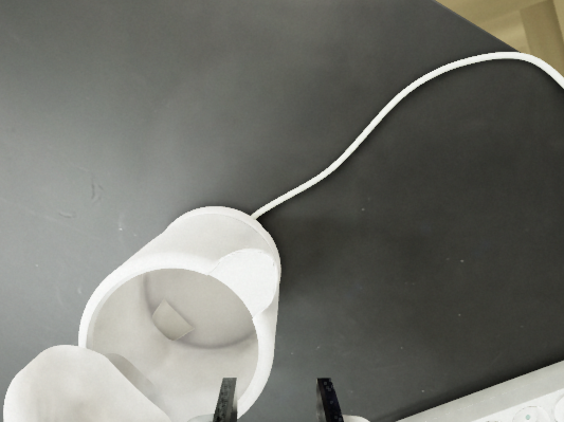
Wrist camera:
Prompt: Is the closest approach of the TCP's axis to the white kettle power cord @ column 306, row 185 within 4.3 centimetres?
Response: No

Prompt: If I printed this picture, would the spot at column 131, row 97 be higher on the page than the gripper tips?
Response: Yes

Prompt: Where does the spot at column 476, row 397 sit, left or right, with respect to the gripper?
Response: Right

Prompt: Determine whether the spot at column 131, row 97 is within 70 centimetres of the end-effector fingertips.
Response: Yes

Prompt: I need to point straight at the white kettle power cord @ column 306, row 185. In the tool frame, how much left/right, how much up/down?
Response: 3.5 centimetres to the right; 9.8 centimetres up

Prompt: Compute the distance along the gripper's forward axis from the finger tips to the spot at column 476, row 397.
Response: 21.4 centimetres

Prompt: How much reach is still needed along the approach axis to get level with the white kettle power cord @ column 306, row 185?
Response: 21.5 centimetres

